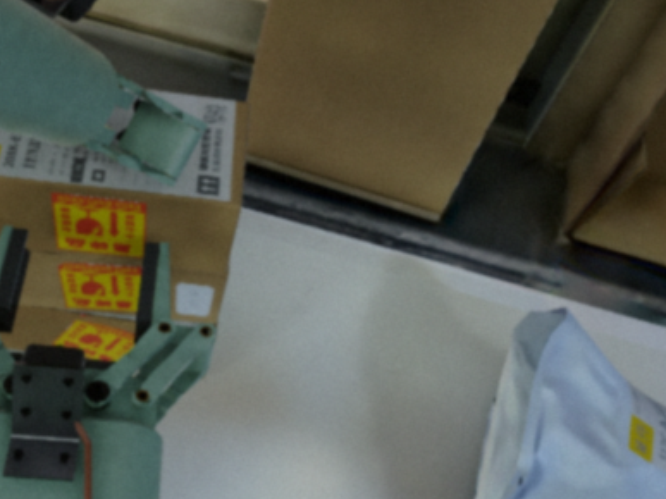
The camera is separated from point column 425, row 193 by 64.6 cm.
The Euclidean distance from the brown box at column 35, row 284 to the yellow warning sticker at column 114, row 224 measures 8.4 cm.
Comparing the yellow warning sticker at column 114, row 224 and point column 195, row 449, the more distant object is point column 195, row 449.
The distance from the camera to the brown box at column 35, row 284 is 47.8 cm.
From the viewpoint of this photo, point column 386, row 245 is 67.2 cm away.
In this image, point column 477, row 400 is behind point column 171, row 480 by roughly 9.2 cm.
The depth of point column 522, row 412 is 50.2 cm.
